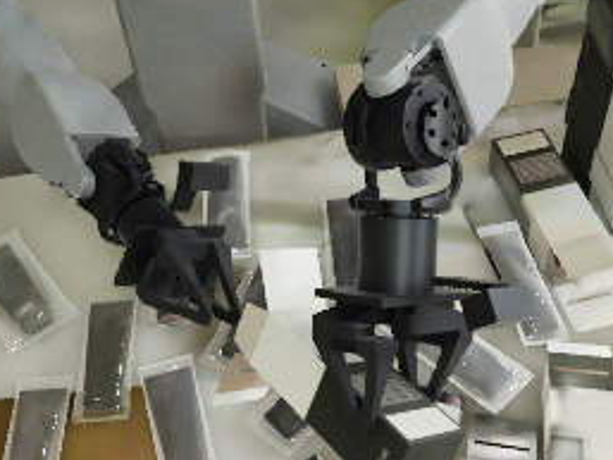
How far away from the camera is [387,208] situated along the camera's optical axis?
2.201 ft

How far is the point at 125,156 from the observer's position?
954 millimetres

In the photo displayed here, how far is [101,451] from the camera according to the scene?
0.94 metres

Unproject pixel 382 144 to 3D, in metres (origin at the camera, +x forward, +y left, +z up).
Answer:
(0.675, -0.053, 0.060)

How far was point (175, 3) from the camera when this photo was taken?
125.5 centimetres

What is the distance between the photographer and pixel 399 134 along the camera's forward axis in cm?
65.7

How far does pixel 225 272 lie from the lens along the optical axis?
2.874ft

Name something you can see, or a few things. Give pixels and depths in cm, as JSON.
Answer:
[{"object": "clear plastic packet", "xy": [110, 311], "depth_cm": 103.1}]

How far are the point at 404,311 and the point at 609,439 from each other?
30.2 centimetres

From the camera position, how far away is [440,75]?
2.398 feet

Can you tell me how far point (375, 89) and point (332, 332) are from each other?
17.2 centimetres

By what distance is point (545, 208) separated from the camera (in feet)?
3.41

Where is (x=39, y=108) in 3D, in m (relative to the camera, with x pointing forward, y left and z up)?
(0.993, 0.280, 0.127)
